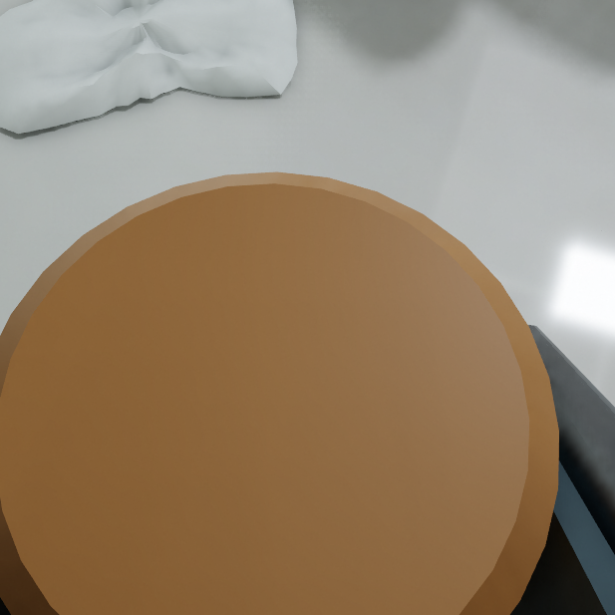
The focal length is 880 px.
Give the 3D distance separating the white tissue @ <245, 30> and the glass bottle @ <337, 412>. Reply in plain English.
The straight-line distance between the white tissue @ <245, 30> and the glass bottle @ <337, 412> is 36.4 cm.
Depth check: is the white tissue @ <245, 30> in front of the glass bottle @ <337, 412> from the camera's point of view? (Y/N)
N
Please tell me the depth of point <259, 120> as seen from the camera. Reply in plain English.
Point <259, 120> has a depth from the camera of 37.8 cm.
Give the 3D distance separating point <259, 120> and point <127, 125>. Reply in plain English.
distance from point <259, 120> to point <127, 125> is roughly 5.6 cm
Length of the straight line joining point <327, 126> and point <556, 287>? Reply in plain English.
Point <327, 126> and point <556, 287> are 11.7 cm apart.
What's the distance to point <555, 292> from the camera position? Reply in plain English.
In this image, the depth of point <555, 292> is roughly 34.7 cm.
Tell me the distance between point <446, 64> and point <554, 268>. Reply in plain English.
In the real scene, point <446, 64> and point <554, 268> are separated by 10.6 cm, point to point.
